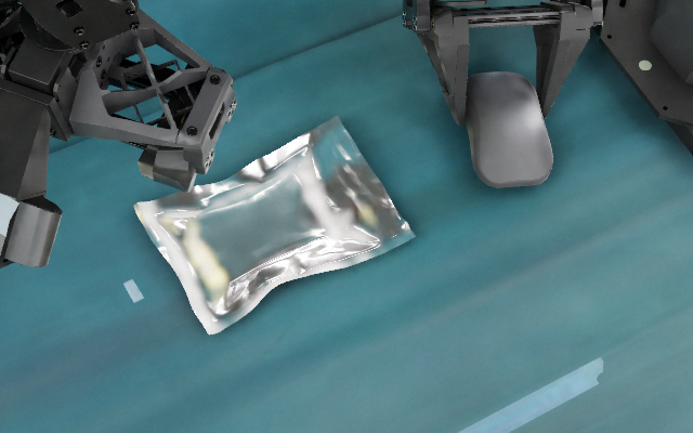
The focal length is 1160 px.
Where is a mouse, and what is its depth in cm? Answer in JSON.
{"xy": [512, 105], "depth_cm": 90.0}
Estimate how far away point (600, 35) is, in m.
0.96
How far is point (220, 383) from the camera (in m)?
0.81
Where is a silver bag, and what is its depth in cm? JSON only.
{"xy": [213, 228], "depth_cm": 84.7}
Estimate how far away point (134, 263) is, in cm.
85.1
